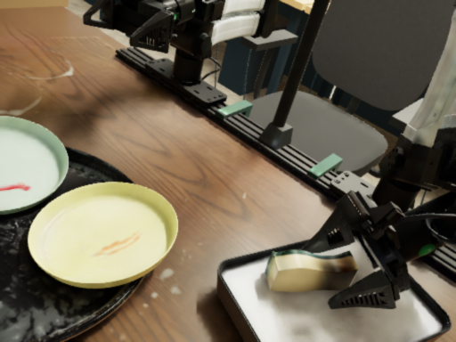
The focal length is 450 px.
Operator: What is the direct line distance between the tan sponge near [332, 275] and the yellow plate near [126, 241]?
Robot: They're about 26.6 centimetres apart.
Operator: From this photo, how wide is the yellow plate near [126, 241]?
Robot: Approximately 18.5 centimetres.
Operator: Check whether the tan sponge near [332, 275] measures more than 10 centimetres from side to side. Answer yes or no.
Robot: no
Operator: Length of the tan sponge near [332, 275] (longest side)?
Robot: I make the tan sponge near [332, 275] about 11.8 centimetres.
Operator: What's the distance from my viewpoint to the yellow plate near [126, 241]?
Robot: Somewhere near 57.9 centimetres.
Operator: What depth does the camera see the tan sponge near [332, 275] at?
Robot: 56.6 centimetres from the camera.
